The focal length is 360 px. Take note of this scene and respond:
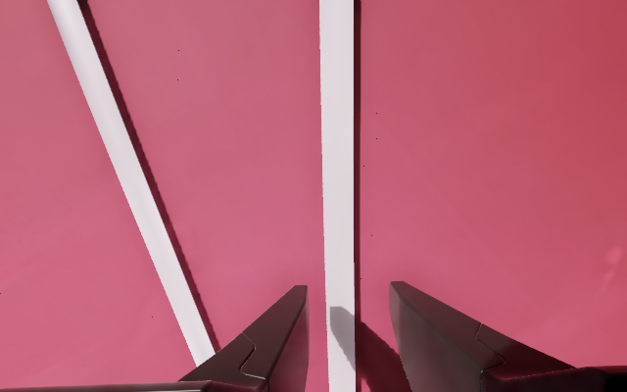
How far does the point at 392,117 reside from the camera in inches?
4.29

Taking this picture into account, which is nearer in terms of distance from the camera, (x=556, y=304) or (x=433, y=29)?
(x=433, y=29)

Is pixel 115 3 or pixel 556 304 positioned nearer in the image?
pixel 115 3

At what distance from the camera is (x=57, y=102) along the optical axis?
107 mm

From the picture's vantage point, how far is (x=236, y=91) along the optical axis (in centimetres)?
10.6

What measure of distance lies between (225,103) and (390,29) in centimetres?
5.3

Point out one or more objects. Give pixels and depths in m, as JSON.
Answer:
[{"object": "white strip", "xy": [332, 21], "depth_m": 0.100}]

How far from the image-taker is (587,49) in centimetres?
10.5

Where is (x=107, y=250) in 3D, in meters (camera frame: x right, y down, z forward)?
(-0.068, 0.018, 0.118)

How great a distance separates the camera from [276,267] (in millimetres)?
120

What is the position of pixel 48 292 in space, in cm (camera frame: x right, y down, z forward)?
(-9.0, 3.3, 12.1)

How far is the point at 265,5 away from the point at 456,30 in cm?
5.6

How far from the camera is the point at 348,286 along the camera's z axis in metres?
0.119

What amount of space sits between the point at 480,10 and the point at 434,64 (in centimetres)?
1.9

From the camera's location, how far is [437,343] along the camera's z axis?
72 millimetres

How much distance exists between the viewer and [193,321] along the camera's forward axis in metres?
0.122

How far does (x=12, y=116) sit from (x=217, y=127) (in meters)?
0.062
